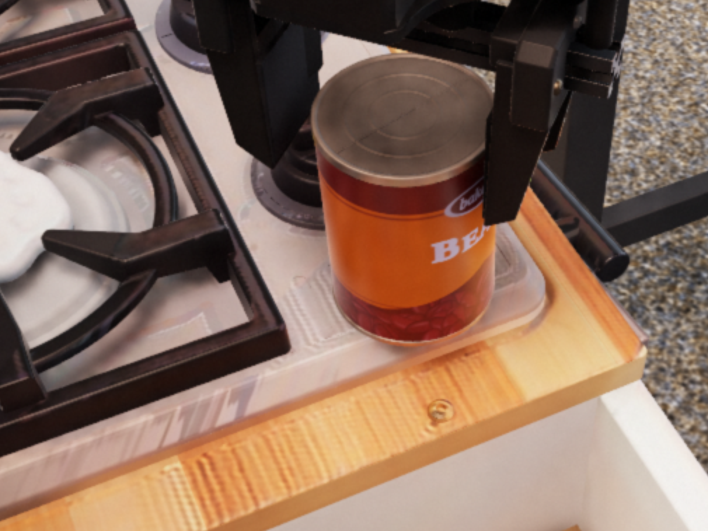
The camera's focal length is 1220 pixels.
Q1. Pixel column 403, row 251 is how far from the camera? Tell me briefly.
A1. Estimated at 293 millimeters.

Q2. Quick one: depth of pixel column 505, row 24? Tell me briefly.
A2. I'd say 248 millimeters.

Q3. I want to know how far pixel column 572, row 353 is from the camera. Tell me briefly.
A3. The depth is 330 millimeters.

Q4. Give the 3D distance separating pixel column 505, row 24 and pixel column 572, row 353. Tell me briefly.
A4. Close to 113 millimeters.

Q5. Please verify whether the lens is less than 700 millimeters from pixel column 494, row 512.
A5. yes

